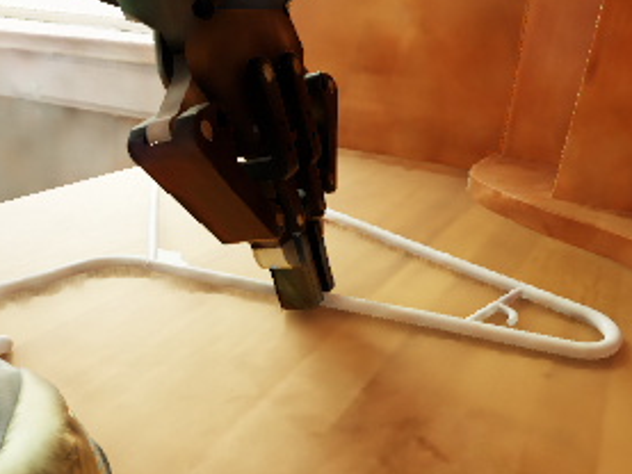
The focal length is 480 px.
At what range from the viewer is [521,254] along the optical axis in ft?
0.983

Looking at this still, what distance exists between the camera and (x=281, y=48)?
0.729 feet

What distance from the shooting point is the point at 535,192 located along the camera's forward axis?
360mm

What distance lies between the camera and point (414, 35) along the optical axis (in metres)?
0.481

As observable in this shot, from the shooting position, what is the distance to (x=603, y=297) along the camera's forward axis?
0.811 ft

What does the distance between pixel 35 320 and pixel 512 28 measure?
413 millimetres

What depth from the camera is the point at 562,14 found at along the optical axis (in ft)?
1.341

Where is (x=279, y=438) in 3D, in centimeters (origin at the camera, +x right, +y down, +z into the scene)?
(-1.2, 7.1, 15.8)

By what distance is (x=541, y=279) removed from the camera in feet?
0.878

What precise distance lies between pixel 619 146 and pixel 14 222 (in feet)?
1.310

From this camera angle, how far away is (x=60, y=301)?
248 mm

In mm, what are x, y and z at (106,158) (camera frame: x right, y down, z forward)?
(-344, -111, 896)

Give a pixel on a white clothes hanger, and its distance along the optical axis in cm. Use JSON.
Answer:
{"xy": [505, 333], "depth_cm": 20.5}
